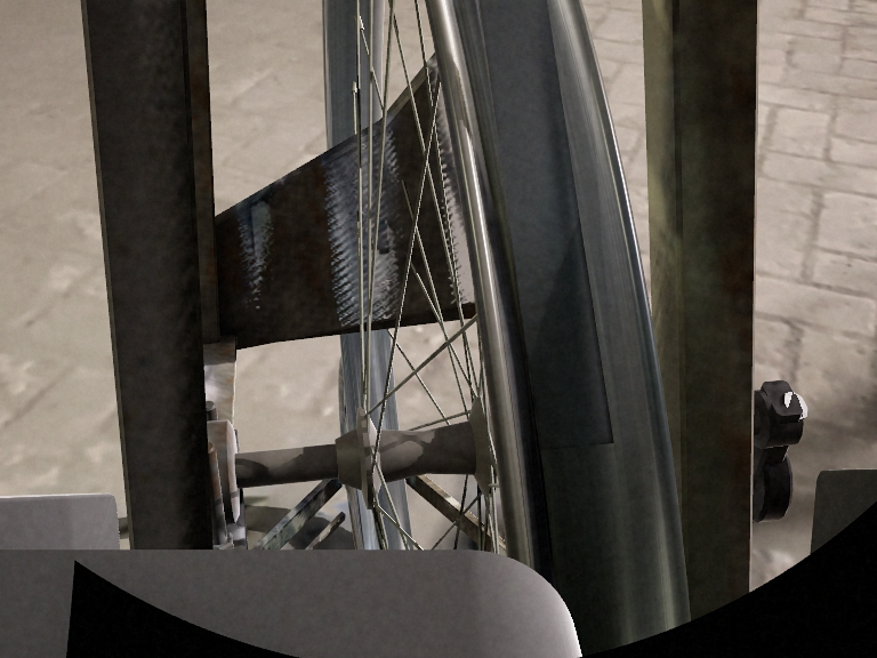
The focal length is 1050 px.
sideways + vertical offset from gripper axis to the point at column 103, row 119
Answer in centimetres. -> left: 9, then up: 5
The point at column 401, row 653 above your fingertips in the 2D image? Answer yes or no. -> no
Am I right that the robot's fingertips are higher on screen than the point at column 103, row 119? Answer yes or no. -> no
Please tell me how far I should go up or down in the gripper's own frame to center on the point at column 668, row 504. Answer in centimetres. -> down: 4
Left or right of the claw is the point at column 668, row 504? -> right
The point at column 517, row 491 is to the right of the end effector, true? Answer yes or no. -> yes
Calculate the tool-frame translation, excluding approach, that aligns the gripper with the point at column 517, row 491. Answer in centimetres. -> right: 1, then down: 3
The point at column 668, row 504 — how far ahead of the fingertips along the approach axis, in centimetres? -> 10
